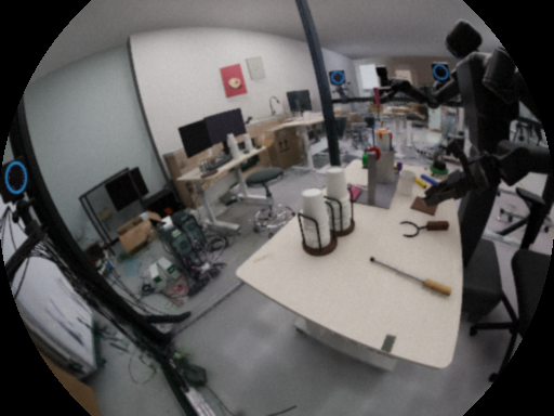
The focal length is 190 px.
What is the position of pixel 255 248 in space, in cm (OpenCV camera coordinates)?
(-17.5, 33.7, 156.5)

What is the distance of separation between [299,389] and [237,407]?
0.311 m

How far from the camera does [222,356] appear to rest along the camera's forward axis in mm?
797

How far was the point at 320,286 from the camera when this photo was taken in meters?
0.433

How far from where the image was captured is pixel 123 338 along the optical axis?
34.42 inches

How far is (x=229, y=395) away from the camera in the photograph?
1.942 ft

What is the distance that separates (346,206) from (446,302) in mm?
385

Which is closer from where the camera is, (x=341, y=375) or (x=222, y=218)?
(x=341, y=375)

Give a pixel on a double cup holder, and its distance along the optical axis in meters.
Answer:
[312,250], 0.533 meters

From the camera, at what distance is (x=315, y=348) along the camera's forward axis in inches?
30.32

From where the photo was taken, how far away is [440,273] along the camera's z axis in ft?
1.121

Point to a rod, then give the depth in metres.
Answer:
(439, 286), 0.298 metres

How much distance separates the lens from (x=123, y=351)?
776 millimetres

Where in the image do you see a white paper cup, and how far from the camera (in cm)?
(318,208), 47.4 cm

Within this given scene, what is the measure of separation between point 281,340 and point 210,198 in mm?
1478

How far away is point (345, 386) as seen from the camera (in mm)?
555

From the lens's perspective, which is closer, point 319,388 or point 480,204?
point 480,204

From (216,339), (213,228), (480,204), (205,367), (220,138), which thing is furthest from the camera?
(213,228)

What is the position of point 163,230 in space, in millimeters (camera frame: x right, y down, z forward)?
(-969, 190, 1442)

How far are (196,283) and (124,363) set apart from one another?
2.904 feet

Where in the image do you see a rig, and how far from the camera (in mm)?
(372, 194), 648 mm
